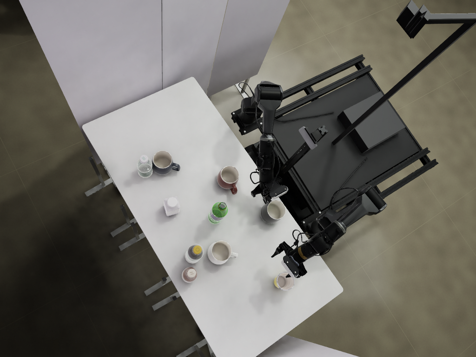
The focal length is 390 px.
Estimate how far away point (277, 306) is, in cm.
163.0
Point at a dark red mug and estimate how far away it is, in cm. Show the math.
Location: (227, 174)
Edges: (226, 189), (229, 165)
Size in pixels = sqrt((229 - 226)**2 + (189 - 165)**2) = 24 px
Physical size ~ 10.1 cm
Distance = focal length * physical size / size in pixels = 390 * 10.1 / 24 = 164.1 cm
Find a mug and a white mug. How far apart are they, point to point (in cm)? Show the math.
Mug: at (275, 208), depth ~ 173.9 cm
White mug: at (214, 253), depth ~ 163.8 cm
Gap in the image plane ~ 32.1 cm
Depth gap = 173.9 - 163.8 = 10.1 cm
Straight-line distance = sqrt(gap in the image plane**2 + depth gap**2) = sqrt(32.1**2 + 10.1**2) = 33.7 cm
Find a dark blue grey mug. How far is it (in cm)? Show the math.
Location: (165, 162)
Edges: (154, 153), (169, 171)
Size in pixels = sqrt((169 - 154)**2 + (171 - 153)**2) = 23 px
Physical size ~ 10.0 cm
Distance = focal length * physical size / size in pixels = 390 * 10.0 / 23 = 169.6 cm
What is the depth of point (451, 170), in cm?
294.3
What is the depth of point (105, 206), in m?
2.390
